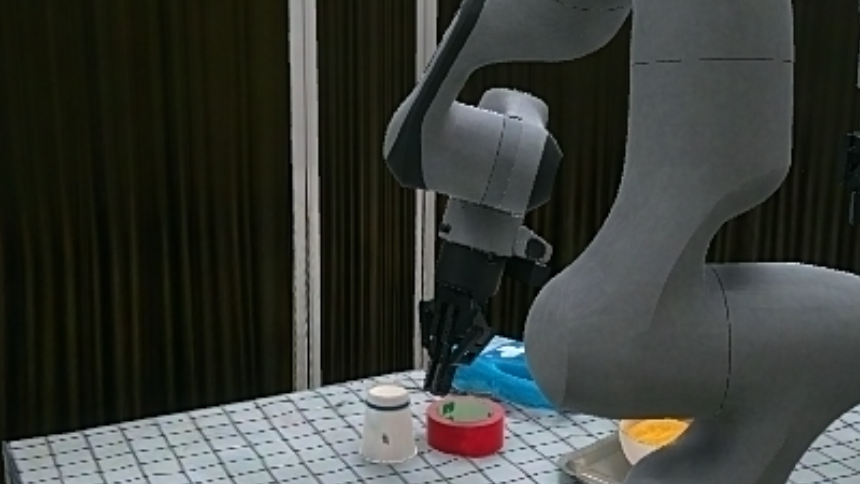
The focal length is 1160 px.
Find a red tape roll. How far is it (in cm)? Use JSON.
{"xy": [443, 422], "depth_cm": 143.9}
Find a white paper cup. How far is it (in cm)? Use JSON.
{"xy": [381, 401], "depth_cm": 141.4}
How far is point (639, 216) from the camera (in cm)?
78.4
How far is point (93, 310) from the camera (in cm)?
177.0
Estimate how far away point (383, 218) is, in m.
2.140
